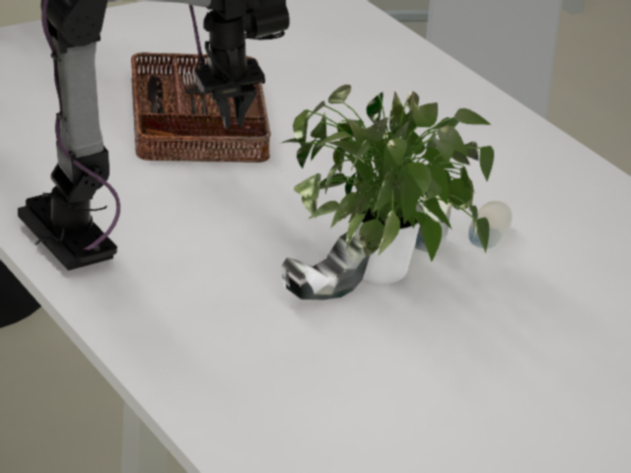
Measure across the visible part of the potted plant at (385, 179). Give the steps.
Real size ~ 27.3 cm
Opposite edges: (379, 283), (389, 114)
Size in the image = sqrt((389 - 379)**2 + (283 - 114)**2) = 169 px
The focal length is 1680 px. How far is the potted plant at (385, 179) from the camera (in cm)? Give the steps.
Distance from the camera = focal length * real size / size in the image = 1680 * 27.3 / 169 = 271.4 cm
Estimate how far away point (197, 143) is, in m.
3.021
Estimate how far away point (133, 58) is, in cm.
319.9
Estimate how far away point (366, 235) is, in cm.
259.2
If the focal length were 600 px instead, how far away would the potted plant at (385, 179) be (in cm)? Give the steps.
Distance from the camera = focal length * real size / size in the image = 600 * 27.3 / 169 = 96.9 cm
